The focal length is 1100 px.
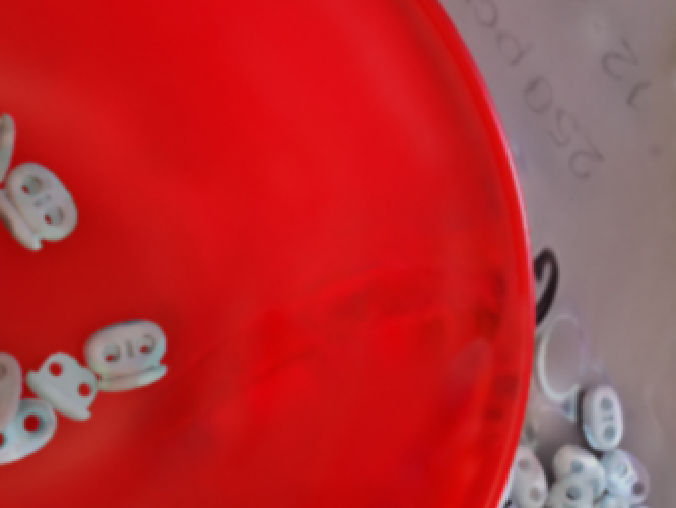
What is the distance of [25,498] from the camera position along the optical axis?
0.303m

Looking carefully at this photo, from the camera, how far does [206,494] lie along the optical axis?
31.6 cm

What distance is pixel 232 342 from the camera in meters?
0.328

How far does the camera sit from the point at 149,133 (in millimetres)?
324

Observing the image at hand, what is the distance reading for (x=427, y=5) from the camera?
0.285 m

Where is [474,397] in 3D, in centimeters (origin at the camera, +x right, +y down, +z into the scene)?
(3.6, 3.8, 29.3)

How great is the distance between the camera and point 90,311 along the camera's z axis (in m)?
0.315

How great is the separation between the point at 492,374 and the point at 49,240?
12.9 centimetres

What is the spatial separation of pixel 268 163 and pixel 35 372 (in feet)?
0.293

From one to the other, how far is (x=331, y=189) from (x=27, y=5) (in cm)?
9.9

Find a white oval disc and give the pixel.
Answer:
[33, 441]

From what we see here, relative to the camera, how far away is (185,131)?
326 mm

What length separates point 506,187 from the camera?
28.9cm

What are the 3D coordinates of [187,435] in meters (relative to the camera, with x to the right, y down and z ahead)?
(-0.044, 0.053, 0.321)

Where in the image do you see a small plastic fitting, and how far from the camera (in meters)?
(47,385), 0.303 meters

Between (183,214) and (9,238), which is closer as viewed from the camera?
(9,238)

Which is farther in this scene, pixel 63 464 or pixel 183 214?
pixel 183 214

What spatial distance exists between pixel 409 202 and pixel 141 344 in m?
0.087
